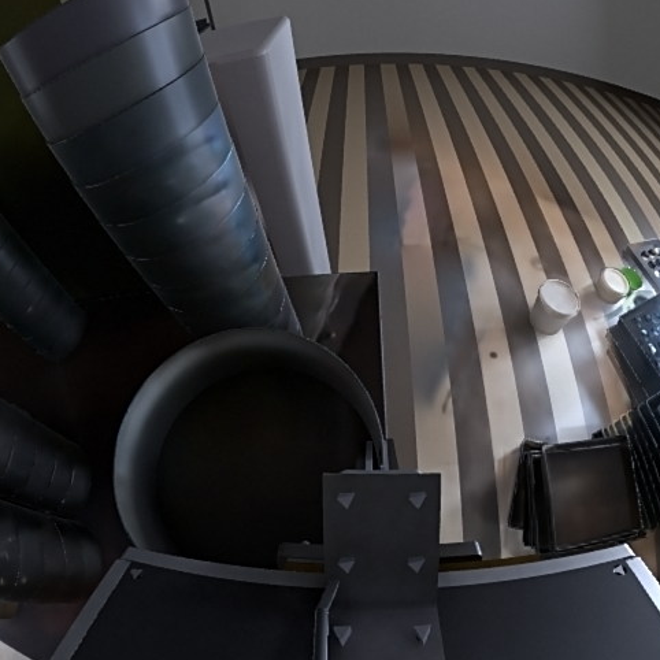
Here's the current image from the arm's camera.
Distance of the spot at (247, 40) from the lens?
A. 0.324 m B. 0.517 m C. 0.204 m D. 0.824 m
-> B
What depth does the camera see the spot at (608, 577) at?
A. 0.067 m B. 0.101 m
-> A
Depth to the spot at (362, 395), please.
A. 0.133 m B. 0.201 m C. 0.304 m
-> B
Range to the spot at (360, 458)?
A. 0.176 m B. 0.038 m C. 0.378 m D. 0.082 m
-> A
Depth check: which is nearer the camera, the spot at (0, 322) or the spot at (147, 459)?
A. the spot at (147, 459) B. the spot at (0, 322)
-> A
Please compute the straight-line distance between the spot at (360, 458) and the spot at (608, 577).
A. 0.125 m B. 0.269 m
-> A
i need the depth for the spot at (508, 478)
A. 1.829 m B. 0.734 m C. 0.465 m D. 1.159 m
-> D
